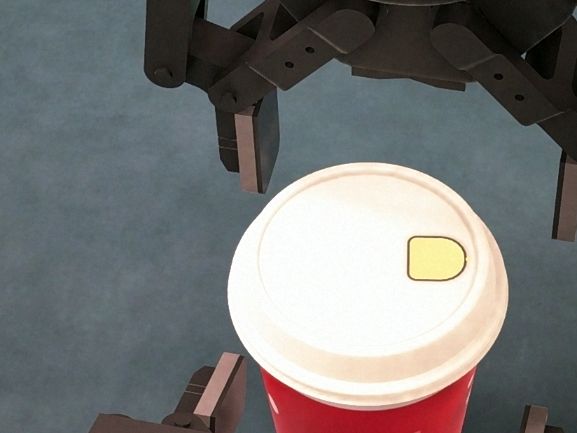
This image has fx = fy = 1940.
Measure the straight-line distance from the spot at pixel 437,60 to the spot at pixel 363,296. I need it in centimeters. Approximately 7 centimeters.
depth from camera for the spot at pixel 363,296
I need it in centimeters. It's 53 centimeters away.
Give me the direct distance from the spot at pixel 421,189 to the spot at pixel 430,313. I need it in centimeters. The distance is about 4 centimeters.
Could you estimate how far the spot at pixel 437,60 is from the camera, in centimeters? 51 centimeters or so.
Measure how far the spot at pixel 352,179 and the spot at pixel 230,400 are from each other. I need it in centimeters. Best guess: 8 centimeters.
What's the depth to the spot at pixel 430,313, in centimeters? The depth is 53 centimeters.
